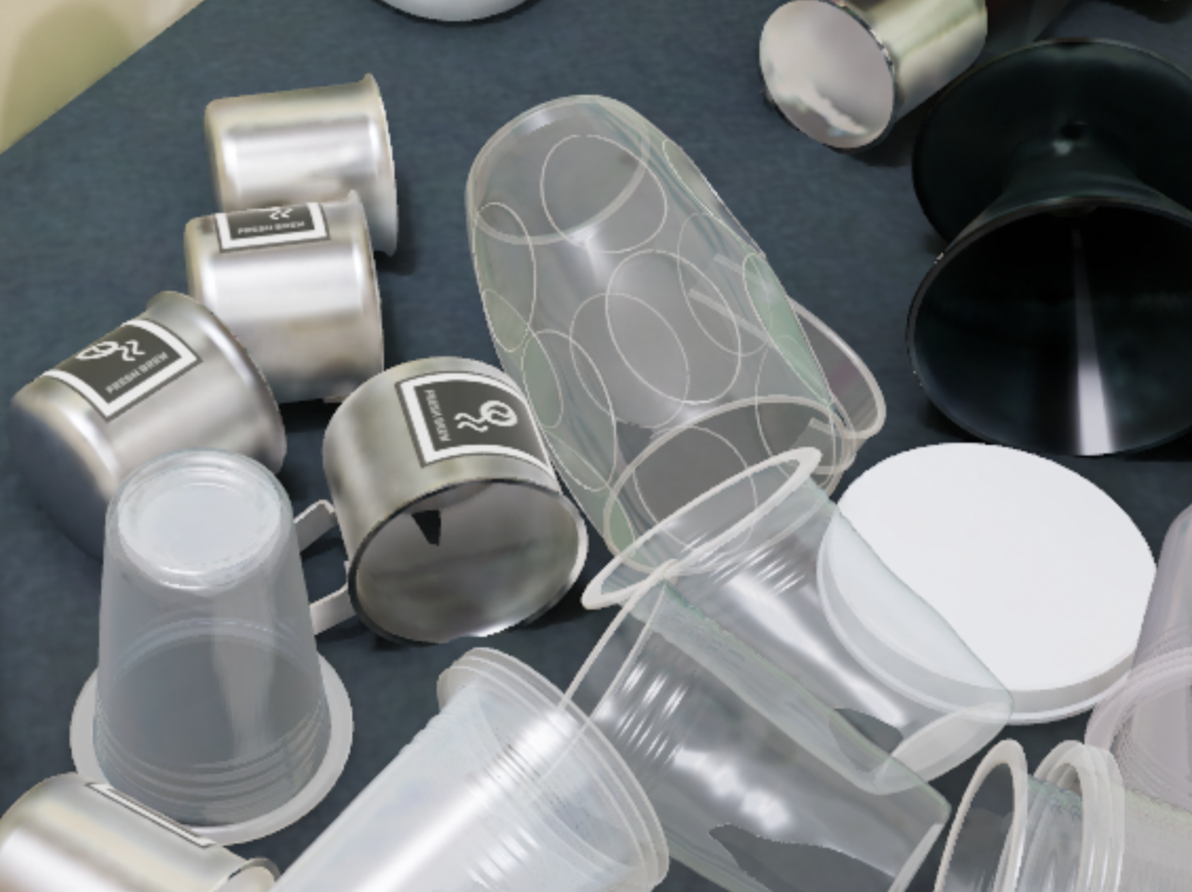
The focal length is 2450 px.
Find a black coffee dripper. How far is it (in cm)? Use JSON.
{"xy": [1123, 351], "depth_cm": 68.4}
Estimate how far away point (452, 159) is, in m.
0.769
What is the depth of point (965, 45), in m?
0.767
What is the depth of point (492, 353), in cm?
70.6
